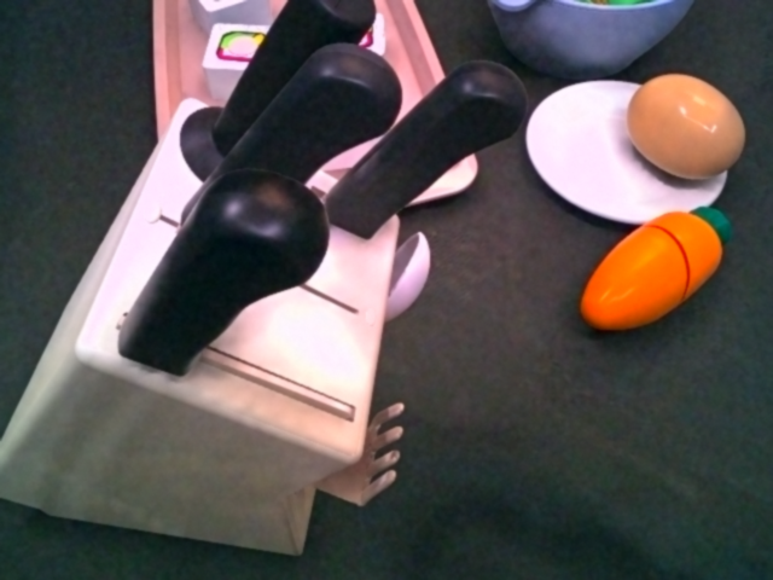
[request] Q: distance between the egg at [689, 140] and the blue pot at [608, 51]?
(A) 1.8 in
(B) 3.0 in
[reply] B
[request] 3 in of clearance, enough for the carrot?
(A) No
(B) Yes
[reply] B
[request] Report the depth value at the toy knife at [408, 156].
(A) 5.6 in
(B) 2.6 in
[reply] A
